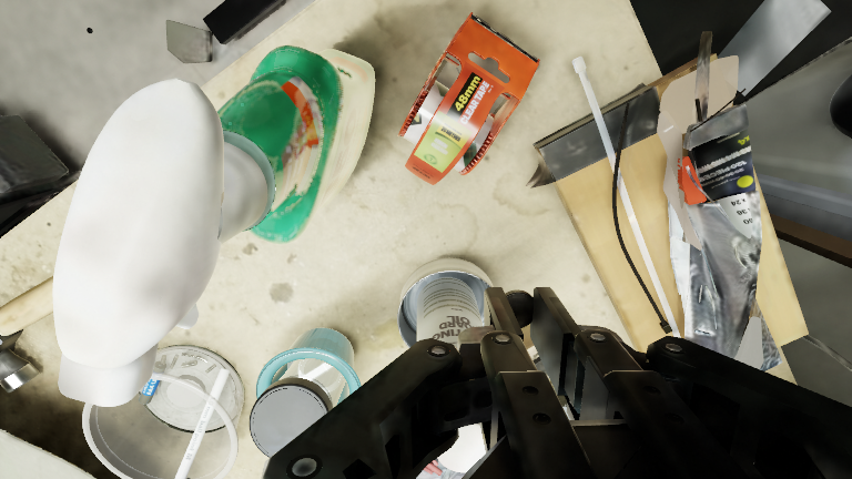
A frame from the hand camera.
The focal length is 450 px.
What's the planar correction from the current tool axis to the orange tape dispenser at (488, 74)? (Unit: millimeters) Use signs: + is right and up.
8, 93
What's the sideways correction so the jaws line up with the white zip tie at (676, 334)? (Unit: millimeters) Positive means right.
182
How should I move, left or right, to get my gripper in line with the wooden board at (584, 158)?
right
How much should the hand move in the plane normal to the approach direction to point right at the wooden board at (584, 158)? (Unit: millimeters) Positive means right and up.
88, 36
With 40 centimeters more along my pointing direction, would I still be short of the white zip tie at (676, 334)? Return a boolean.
false
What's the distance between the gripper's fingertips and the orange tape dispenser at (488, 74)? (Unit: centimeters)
17.7
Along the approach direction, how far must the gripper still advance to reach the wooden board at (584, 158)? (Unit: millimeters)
188
